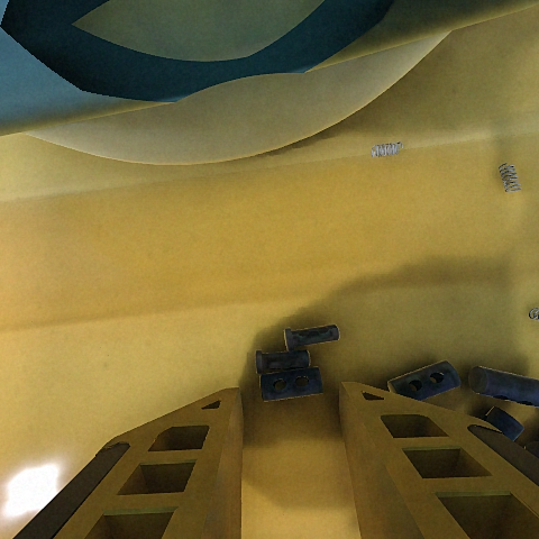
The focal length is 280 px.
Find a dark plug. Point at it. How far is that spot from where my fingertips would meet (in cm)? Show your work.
Where the fingertips would meet: pixel (290, 395), depth ≈ 8.8 cm
Dark plug: pixel (286, 362), depth ≈ 8.7 cm
Forward = object depth − fingertip depth = 8.7 − 8.8 = -0.1 cm
Right of the fingertips ≈ -0.1 cm
Down from the fingertips ≈ -1.1 cm
Distance = √(forward² + right² + down²) = √((-0.1)² + (-0.1)² + (-1.1)²) = 1.1 cm
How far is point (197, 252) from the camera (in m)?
0.10
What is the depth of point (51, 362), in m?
0.10
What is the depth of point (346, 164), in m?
0.10
